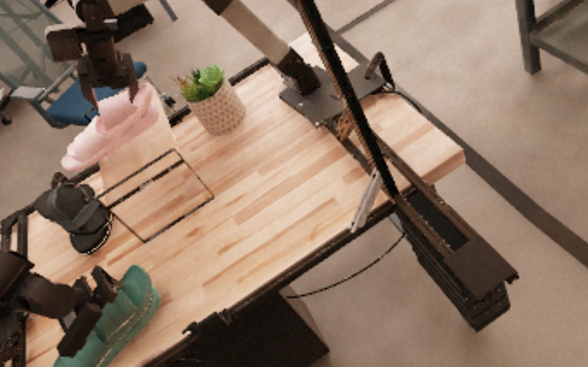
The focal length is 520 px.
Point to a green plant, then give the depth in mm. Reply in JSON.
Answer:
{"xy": [223, 118], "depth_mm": 1397}

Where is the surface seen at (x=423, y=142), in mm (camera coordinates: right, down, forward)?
(284, -91, 1110)

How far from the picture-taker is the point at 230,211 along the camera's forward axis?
122.9cm

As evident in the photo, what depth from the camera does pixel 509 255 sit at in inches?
68.53

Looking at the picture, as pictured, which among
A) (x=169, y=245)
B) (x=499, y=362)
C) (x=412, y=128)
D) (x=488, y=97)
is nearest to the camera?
(x=412, y=128)

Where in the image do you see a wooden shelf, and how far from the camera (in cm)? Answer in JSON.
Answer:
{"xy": [116, 176], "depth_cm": 124.5}

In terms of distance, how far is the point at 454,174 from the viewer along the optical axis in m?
2.055

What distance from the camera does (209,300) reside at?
1.082 m

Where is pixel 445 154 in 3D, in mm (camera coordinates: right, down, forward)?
(319, -62, 1062)

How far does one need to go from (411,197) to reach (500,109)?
1.364 meters

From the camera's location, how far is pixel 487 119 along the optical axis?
2.166 metres

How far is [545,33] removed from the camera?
6.666 ft

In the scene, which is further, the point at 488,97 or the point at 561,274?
the point at 488,97

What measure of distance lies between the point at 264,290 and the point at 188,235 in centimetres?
28.7

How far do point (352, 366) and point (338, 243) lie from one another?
0.861 m

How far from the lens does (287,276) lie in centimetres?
103.7

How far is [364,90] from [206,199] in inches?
18.78

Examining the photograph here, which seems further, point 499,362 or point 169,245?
point 499,362

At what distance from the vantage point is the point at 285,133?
4.364 feet
